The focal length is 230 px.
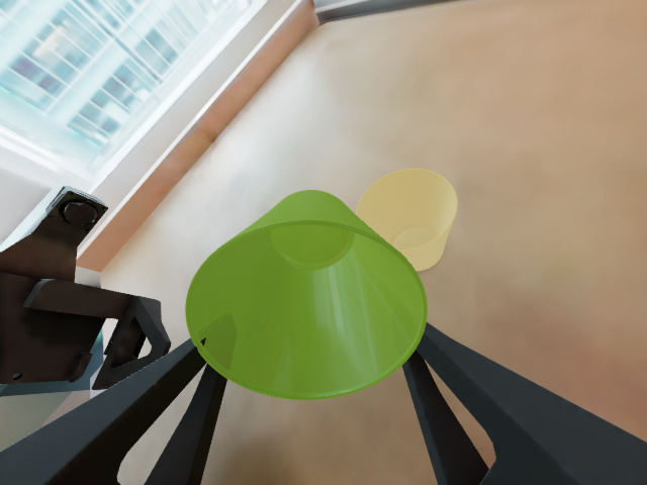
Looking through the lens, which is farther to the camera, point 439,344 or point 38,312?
point 38,312

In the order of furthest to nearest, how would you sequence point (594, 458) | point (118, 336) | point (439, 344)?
point (118, 336), point (439, 344), point (594, 458)

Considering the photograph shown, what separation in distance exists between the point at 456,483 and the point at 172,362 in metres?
0.094

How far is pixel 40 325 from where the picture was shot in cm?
16.0

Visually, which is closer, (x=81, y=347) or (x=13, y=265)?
(x=13, y=265)

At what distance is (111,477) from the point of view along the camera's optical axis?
1.86 inches

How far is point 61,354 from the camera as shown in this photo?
167 mm

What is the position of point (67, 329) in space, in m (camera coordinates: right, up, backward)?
(-0.193, -0.066, -0.171)

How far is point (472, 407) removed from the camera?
5.5 cm

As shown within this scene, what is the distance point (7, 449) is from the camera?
0.043 m

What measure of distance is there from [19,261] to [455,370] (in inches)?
10.40

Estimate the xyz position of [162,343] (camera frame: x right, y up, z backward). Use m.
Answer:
(-0.104, -0.065, -0.146)

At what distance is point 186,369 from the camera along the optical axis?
0.071m

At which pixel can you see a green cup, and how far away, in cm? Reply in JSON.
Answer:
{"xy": [356, 317], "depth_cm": 11.6}

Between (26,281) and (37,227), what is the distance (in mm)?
38

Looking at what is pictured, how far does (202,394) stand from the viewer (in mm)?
87

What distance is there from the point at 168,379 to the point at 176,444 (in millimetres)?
34

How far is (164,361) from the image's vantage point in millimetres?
69
